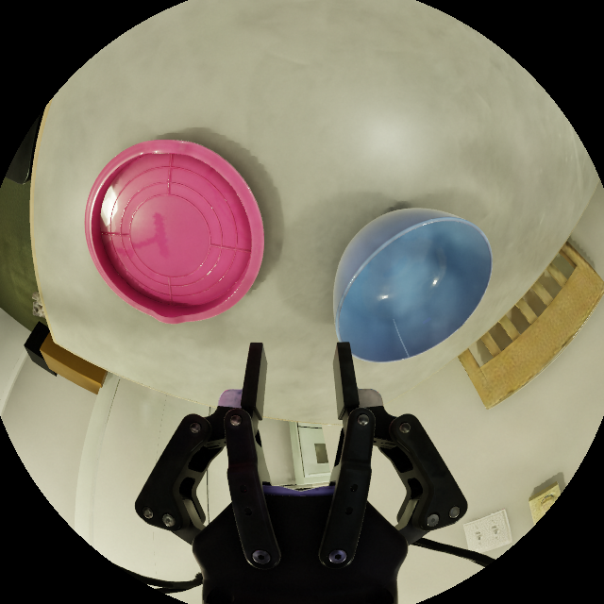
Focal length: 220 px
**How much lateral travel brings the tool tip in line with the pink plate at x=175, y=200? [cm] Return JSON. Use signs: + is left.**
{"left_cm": 10.2}

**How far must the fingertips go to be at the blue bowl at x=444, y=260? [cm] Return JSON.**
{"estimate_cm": 17.6}

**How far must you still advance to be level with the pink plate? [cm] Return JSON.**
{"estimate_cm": 9.0}

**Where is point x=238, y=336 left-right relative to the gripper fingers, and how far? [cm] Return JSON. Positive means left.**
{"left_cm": 7.7}

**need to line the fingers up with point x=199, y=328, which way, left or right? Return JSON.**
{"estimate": "left"}

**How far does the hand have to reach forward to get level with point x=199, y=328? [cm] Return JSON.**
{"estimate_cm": 8.7}

